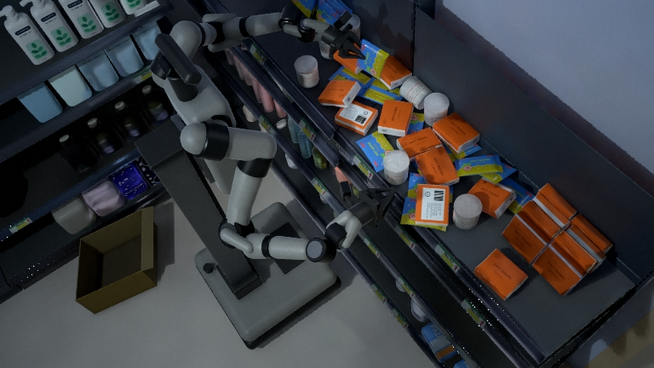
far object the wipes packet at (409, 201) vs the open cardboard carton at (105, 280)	The open cardboard carton.
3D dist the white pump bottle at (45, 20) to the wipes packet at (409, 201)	1.36 m.
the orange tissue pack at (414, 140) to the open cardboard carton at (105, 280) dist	1.75 m.
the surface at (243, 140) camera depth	1.52 m.
